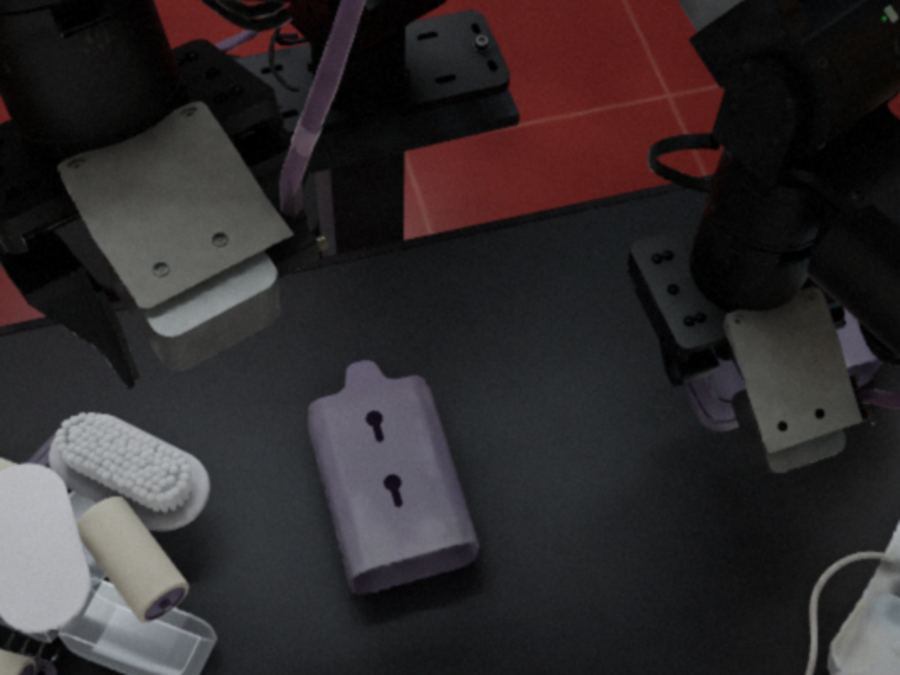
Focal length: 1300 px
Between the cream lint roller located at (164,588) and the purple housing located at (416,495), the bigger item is the purple housing.
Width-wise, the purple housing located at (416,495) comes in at 7.4cm.
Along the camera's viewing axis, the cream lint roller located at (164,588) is 65.9cm out.
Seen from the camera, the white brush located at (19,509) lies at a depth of 68.0cm.
